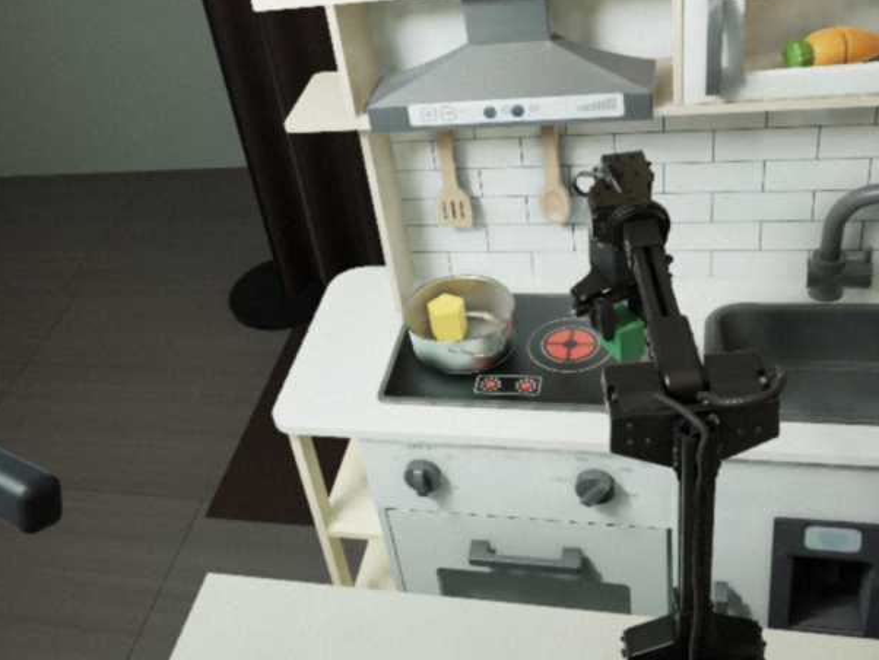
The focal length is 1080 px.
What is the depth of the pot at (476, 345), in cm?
113.9
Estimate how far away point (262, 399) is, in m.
2.063
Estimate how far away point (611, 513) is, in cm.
111.1
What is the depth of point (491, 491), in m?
1.139
